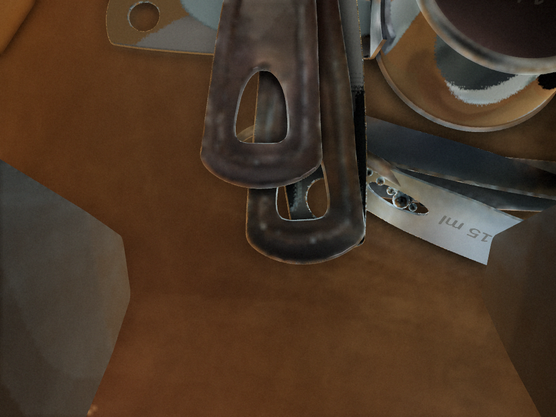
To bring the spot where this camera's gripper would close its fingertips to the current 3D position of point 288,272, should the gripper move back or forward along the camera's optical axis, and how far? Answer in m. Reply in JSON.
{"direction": "forward", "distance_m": 0.062}

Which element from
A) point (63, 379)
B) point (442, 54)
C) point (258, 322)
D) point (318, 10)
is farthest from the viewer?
point (258, 322)

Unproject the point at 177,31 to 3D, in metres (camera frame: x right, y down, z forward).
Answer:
(-0.027, -0.047, 0.167)

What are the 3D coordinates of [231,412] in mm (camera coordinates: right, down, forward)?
(-12, 51, 155)

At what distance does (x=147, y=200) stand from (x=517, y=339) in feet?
0.341

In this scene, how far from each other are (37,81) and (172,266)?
0.062m

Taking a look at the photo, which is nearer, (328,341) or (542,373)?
(542,373)

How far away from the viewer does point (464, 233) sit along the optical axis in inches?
5.88

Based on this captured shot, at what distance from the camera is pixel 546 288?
7.7 cm

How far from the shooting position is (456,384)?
0.156 metres

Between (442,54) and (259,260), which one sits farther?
(259,260)

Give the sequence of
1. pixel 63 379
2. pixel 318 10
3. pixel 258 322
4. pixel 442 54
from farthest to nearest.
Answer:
pixel 258 322 → pixel 442 54 → pixel 318 10 → pixel 63 379

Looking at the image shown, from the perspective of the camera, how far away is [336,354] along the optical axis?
0.516 ft

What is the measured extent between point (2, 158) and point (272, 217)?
0.091 metres

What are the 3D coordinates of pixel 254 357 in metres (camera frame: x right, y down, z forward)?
(-0.006, 0.037, 0.157)

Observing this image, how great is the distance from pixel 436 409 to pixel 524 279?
83 mm

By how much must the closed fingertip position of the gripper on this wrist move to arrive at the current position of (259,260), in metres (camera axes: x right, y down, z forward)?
(-0.009, 0.005, 0.063)

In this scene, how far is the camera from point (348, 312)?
0.159 m

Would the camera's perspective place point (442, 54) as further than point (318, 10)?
Yes

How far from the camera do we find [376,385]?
0.156m

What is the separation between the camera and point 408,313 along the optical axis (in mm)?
159

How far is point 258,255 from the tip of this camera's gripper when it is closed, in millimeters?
64

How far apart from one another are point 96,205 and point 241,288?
0.143 ft

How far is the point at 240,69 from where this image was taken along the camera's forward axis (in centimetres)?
10.8

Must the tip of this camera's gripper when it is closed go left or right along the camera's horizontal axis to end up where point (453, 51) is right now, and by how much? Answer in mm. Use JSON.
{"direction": "right", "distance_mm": 33}

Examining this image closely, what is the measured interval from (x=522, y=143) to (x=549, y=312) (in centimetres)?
9.9

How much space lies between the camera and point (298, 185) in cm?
12.3
